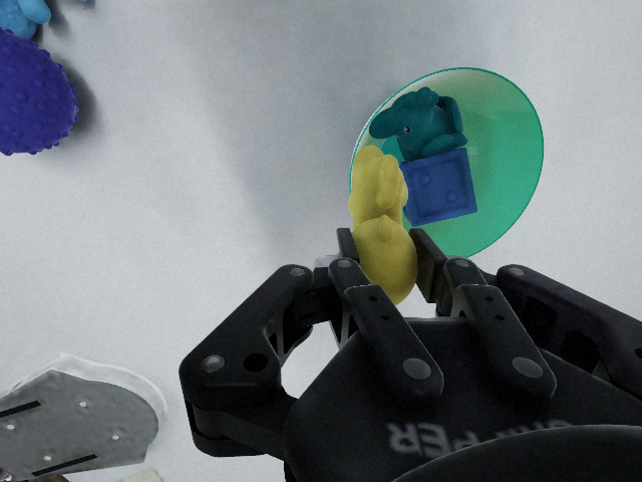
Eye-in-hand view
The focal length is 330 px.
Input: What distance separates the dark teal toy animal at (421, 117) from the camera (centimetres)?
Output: approximately 23.9 cm
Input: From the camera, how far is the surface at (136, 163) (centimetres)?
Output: approximately 30.2 cm
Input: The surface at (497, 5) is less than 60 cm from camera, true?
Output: yes
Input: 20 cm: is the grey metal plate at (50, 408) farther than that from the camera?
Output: yes
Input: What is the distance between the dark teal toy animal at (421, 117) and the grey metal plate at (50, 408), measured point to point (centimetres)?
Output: approximately 52.1 cm
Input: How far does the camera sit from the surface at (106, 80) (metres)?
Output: approximately 0.272 m
